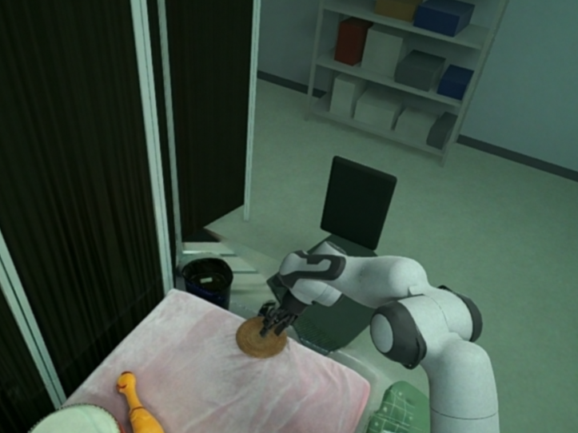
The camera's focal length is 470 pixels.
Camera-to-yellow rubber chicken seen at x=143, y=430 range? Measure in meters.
around 1.16 m
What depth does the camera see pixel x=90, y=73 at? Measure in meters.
around 1.30 m
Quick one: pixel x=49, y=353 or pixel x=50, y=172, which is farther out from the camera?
pixel x=49, y=353
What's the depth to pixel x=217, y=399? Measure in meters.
around 1.28 m
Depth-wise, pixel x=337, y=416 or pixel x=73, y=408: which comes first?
pixel x=73, y=408
